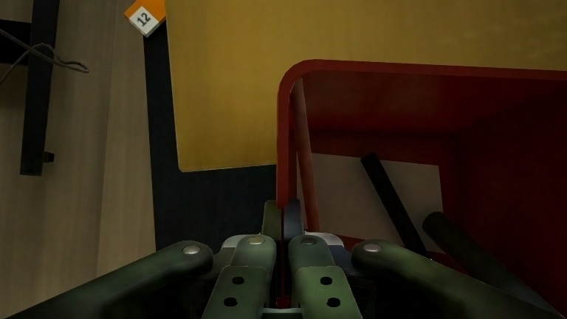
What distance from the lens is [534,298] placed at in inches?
8.10

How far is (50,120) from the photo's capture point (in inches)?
46.66

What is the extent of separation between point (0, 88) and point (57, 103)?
13.7cm

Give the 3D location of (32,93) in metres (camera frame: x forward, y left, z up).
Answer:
(1.068, 0.570, 0.150)

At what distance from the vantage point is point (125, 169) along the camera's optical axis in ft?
3.999

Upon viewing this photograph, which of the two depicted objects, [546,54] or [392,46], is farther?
[546,54]

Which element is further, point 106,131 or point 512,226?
point 106,131

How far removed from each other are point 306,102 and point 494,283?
0.122 m

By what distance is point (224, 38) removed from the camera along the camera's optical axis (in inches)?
13.62

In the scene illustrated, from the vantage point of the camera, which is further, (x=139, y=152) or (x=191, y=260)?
(x=139, y=152)

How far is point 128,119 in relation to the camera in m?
1.224

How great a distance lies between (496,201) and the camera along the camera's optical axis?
0.250 metres

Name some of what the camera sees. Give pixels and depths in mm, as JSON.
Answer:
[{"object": "dark pen", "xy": [394, 208], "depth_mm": 261}, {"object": "pinkish-brown rod", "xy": [298, 88], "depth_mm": 181}]

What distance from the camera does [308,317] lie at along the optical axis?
9.9cm

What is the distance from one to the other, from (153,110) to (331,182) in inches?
25.22

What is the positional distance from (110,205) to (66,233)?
0.414 feet

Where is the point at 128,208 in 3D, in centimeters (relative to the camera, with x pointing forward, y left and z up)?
(121.8, 40.1, -12.7)

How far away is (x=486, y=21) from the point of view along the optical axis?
39.3 centimetres
